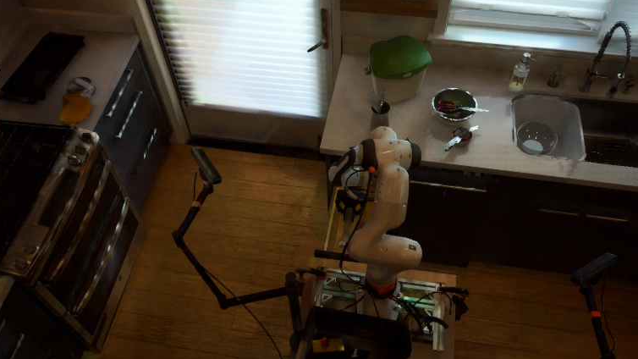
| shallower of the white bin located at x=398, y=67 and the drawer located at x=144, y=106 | white bin |
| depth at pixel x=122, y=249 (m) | 3.0 |
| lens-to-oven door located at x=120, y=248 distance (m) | 3.0 |
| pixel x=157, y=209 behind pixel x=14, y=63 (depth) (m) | 0.5 |
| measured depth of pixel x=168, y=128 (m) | 3.6 |
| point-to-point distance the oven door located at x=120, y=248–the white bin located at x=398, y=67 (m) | 1.7 |
